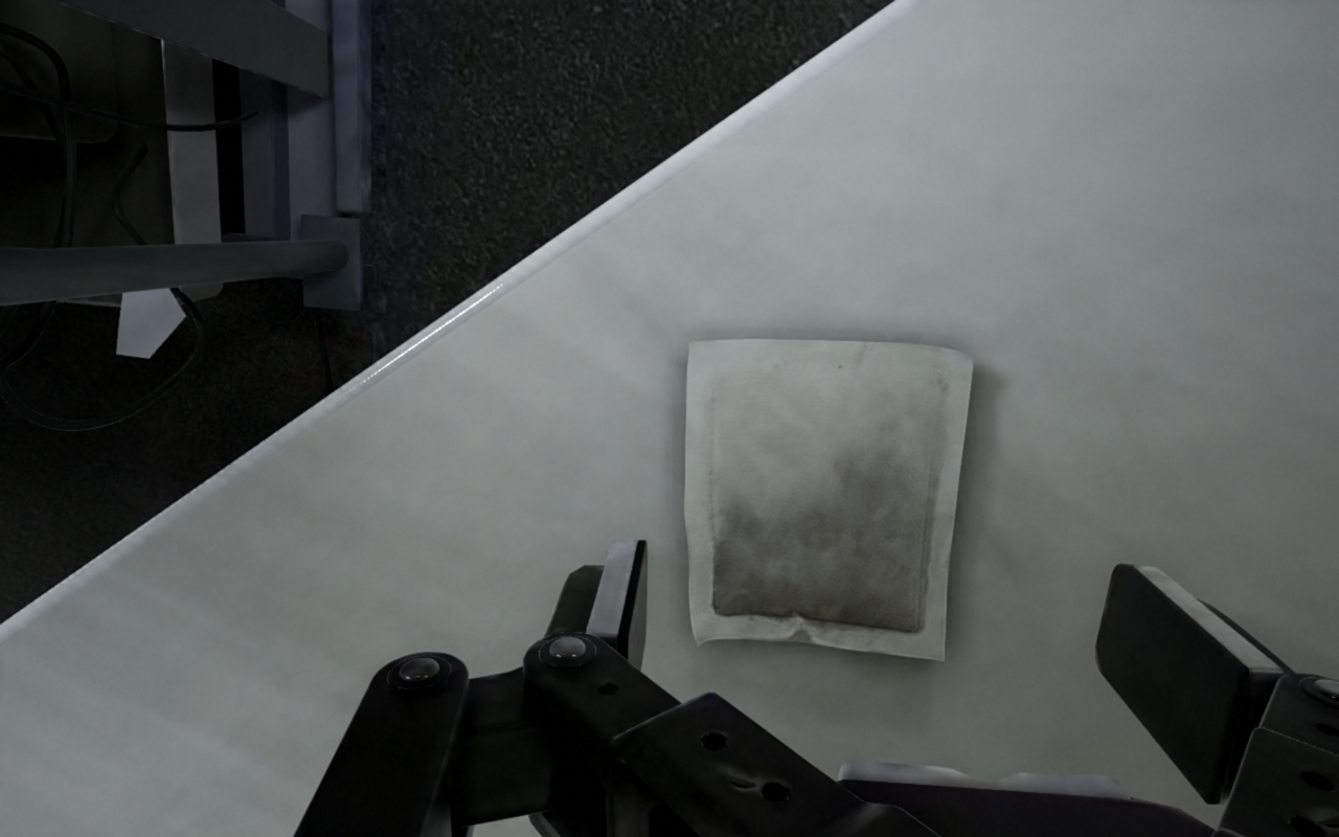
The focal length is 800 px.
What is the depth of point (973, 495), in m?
0.20
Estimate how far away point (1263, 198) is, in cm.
17.4
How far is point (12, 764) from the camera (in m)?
0.23
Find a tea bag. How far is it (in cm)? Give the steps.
Location: (791, 556)
Edge pixels: (814, 644), (831, 341)
Apparent size = √((831 − 814)² + (644 − 341)²) = 303 px
Real size ≈ 7.4 cm
Depth = focal length × real size / apparent size = 800 × 7.4 / 303 = 19.5 cm
